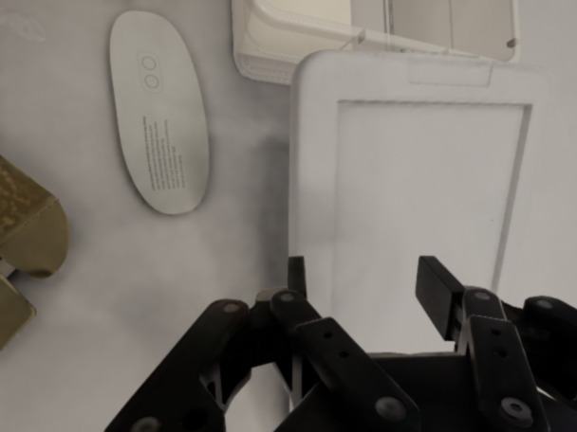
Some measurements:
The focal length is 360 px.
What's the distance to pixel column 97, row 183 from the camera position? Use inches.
~9.7 in
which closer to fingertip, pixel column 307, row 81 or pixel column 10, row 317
pixel column 307, row 81
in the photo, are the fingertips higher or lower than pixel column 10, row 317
higher
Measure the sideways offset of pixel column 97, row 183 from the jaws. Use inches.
6.5 in left
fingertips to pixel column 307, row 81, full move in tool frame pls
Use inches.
0.9 in left, 3.4 in up, 1.5 in forward
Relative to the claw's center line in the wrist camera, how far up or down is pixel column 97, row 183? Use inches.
1.0 in up
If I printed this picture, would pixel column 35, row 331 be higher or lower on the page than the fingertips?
lower
